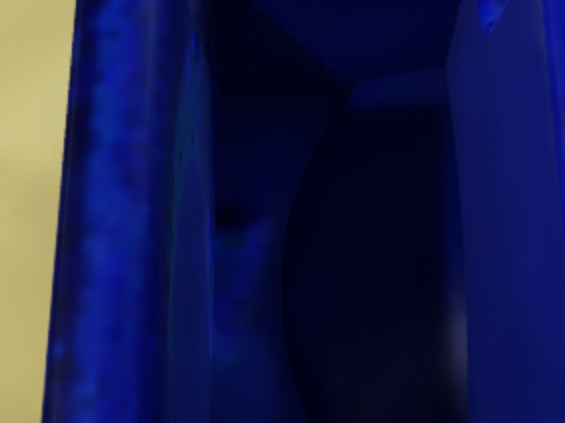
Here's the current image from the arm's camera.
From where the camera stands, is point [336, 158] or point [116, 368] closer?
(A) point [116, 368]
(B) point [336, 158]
A
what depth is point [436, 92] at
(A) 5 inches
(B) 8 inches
B
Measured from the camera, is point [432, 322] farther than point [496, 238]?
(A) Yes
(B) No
A
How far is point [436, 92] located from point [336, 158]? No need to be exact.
1 inch
